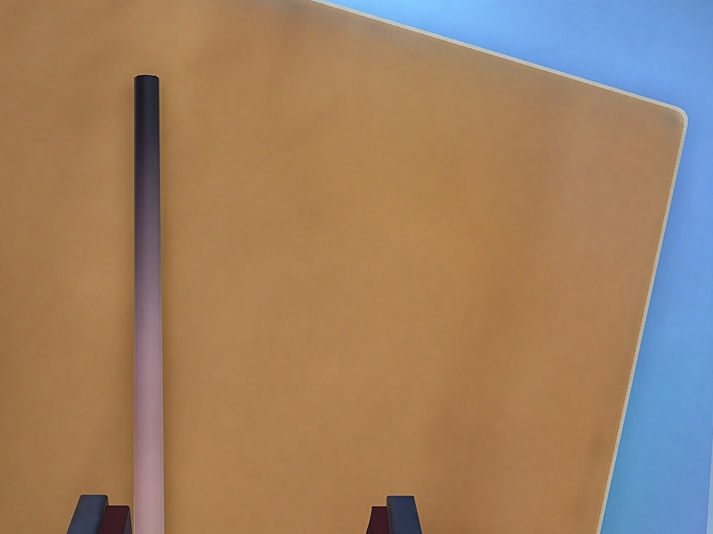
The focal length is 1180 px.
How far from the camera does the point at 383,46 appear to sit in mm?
240

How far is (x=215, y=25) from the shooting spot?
234 millimetres

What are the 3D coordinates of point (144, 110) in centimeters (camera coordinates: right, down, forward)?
(-4.0, -3.0, 22.5)

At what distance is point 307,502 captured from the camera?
22.8 cm

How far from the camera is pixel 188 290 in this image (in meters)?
0.23

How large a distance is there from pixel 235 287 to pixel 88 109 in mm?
45

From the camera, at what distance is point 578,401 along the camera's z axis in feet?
0.79

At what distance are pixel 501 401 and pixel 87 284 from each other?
85mm

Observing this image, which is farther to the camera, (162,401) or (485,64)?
(485,64)

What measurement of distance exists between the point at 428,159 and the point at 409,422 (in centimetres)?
5.3

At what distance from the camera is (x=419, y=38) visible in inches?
9.50

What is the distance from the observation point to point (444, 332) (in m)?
0.24

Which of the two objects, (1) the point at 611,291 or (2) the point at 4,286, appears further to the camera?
(1) the point at 611,291

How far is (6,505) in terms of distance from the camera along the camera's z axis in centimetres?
21.7

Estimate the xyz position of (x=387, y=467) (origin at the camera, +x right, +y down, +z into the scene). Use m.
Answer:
(0.006, 0.039, 0.232)

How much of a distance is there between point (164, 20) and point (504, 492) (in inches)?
4.53
